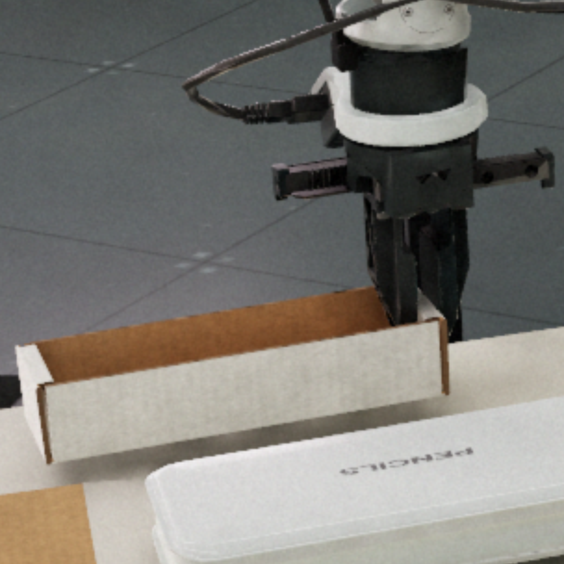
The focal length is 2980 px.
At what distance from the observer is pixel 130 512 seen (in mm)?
1232

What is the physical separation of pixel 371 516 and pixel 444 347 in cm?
16.2

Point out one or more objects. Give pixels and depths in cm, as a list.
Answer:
- white box (277, 512): 114.5 cm
- cardboard box (206, 370): 125.6 cm

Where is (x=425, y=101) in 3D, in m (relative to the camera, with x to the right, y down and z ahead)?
(0.060, -0.075, 1.243)

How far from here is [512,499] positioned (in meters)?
1.14

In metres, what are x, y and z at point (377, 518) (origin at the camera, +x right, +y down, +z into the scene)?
(0.036, 0.090, 1.135)

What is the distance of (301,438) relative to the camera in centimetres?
128.8

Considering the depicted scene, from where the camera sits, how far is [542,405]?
1.21m

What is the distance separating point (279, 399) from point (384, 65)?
0.491ft

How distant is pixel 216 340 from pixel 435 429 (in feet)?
0.47

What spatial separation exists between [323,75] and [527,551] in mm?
269

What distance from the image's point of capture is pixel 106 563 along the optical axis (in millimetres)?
1190

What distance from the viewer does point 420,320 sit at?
128.7 centimetres

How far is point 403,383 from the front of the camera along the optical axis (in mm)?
1282

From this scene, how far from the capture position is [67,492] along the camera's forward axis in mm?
1116
